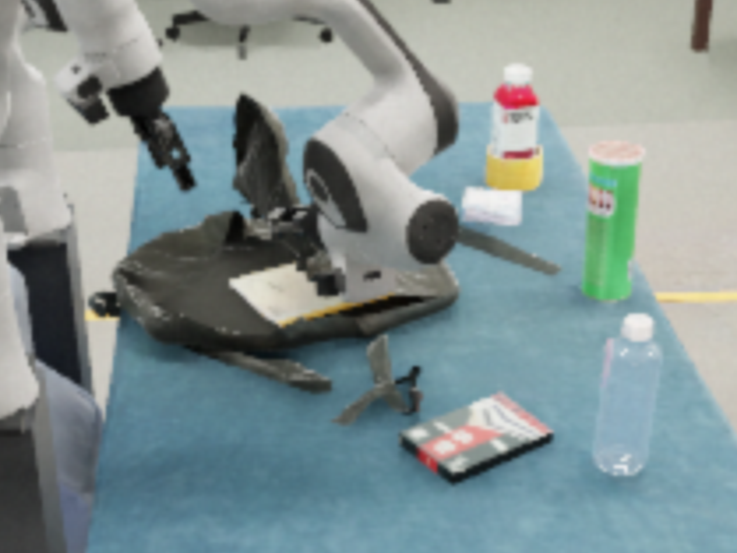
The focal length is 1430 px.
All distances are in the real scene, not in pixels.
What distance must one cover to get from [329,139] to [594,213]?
526 millimetres

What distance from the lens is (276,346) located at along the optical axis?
175.4 cm

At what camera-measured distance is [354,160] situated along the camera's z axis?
1441mm

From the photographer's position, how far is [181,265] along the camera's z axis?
1.971m

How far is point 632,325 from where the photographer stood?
57.93 inches

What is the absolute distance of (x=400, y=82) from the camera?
1.479 m

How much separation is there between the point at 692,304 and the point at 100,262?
153.3 cm

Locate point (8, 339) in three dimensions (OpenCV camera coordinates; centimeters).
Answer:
(-40.8, 7.2, 162.9)

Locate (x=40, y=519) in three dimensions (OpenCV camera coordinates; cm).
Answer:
(-38.7, 28.7, 169.0)

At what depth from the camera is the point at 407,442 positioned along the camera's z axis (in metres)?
1.575

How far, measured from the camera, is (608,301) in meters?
1.895

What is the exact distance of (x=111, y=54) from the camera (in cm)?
171.1

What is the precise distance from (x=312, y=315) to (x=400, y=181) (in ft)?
1.445
